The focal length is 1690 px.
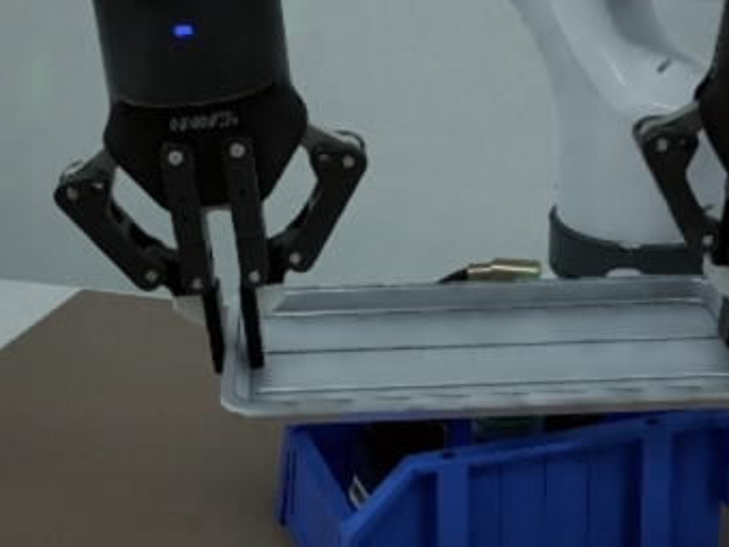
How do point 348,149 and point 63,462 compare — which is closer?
point 348,149

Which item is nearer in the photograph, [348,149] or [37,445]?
[348,149]

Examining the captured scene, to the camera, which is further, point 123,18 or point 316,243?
point 316,243

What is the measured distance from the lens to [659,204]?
99.6cm

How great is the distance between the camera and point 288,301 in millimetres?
796

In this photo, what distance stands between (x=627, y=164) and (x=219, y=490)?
0.328 metres

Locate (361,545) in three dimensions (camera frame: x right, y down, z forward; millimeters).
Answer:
(-1, 112, 695)

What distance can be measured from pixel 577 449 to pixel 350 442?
121 mm

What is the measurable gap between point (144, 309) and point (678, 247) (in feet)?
1.071

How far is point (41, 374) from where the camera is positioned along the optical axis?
95.6cm

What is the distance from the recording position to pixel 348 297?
797 millimetres

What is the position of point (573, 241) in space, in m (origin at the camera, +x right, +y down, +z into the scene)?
(0.127, -0.020, 1.027)

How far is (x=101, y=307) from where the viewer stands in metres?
1.046

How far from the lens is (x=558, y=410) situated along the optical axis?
681mm

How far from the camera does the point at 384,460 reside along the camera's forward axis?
0.744m

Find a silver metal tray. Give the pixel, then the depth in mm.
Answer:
(547, 350), 749 mm

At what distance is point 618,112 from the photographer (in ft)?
3.220

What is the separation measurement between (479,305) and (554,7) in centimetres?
25.3
